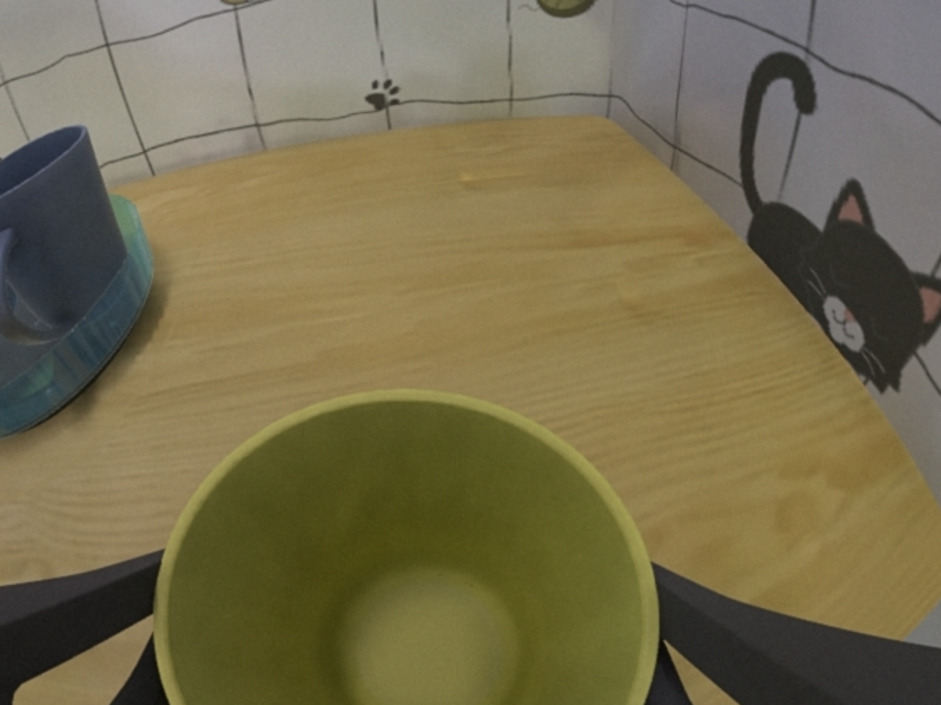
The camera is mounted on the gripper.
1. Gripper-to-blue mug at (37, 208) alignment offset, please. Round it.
Left 19 centimetres, up 9 centimetres.
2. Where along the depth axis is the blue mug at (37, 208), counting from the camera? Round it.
17 centimetres.
